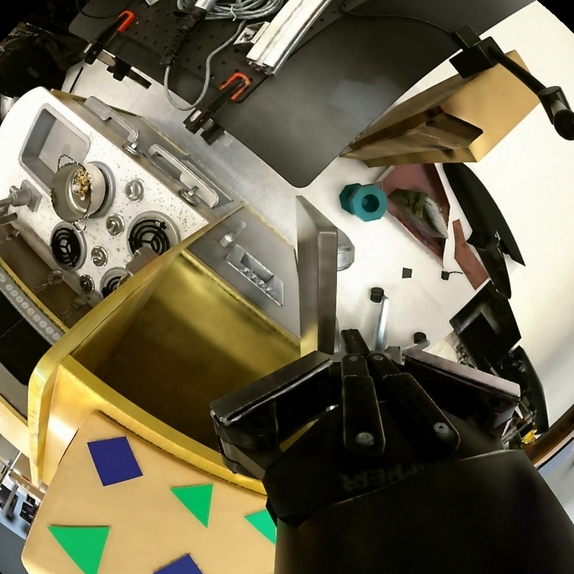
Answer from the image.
the spot at pixel [363, 307] distance from viewpoint: 1239 millimetres
closer to camera (the grey cable seen at [228, 13] vs the spot at pixel [197, 549]): the spot at pixel [197, 549]
the silver pot seen at [64, 203] depth value: 448 millimetres
Euclidean the silver pot seen at [64, 203]–the grey door seen at [322, 331]: 644 millimetres
lens-to-grey door seen at [322, 331] distance: 132 millimetres
measured distance the spot at pixel [137, 166] to the grey cable seen at [228, 13]: 354 millimetres
the spot at pixel [364, 277] depth from viewpoint: 1183 millimetres
camera-to-spot at pixel [50, 431] distance: 156 millimetres
